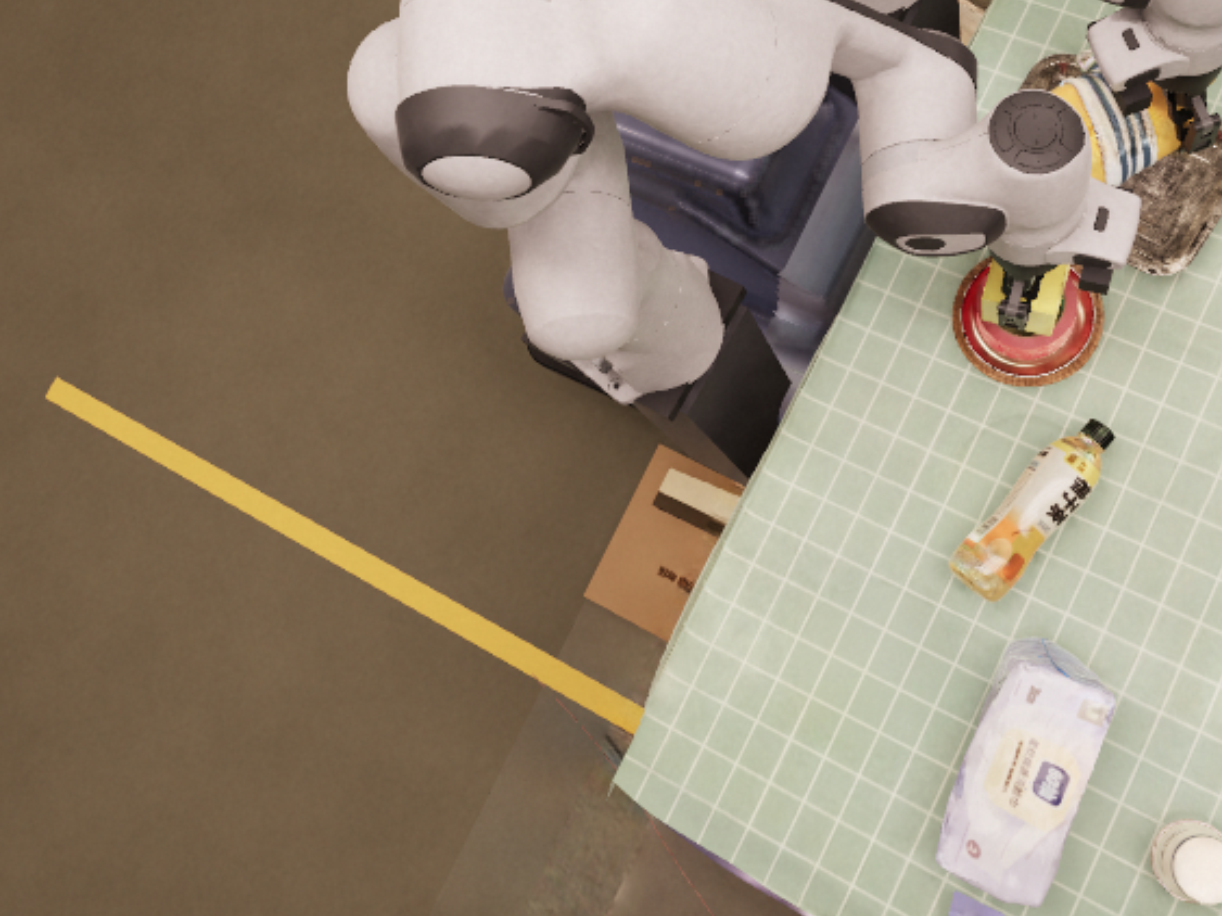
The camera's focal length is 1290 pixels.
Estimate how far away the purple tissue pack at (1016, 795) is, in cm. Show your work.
Real size ≈ 23.9 cm
Opposite edges: (983, 889), (1068, 651)
Size in pixels = √((1068 - 983)² + (889 - 651)²) = 253 px
Depth = focal length · real size / size in pixels = 1290 · 23.9 / 253 = 121.9 cm
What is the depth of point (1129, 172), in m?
1.29
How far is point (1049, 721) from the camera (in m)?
1.18
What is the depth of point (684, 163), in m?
1.49
